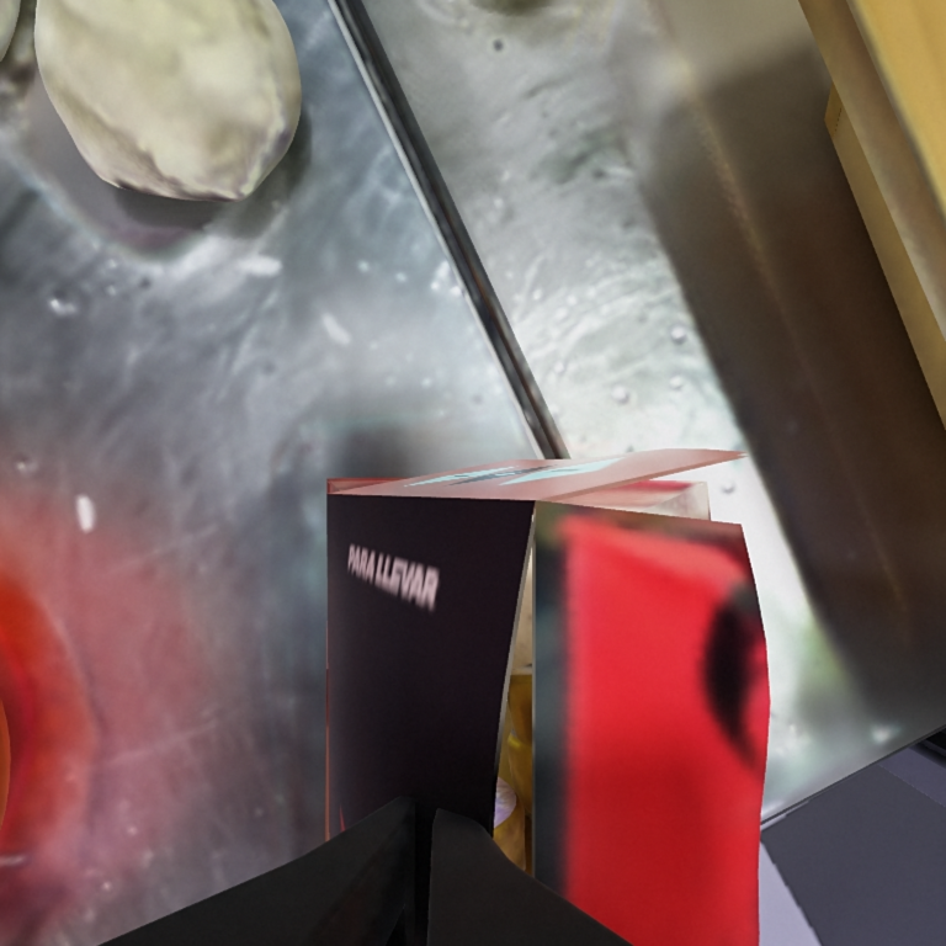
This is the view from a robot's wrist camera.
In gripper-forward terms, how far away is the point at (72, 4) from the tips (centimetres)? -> 5.2 centimetres.
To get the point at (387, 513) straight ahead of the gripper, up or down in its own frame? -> Move the gripper up.
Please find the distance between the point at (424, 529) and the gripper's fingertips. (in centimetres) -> Close to 4.6 centimetres.
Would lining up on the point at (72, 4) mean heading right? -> no
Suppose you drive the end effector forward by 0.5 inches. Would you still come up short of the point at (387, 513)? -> yes
